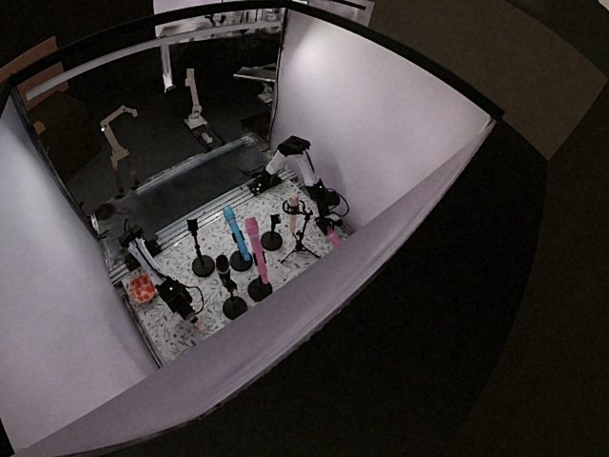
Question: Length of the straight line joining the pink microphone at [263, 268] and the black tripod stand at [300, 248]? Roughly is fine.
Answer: 39 centimetres

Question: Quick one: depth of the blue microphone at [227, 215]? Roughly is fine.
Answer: 106 centimetres

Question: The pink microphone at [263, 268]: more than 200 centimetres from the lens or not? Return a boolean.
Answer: False

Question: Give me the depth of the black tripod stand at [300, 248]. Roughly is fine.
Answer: 127 centimetres

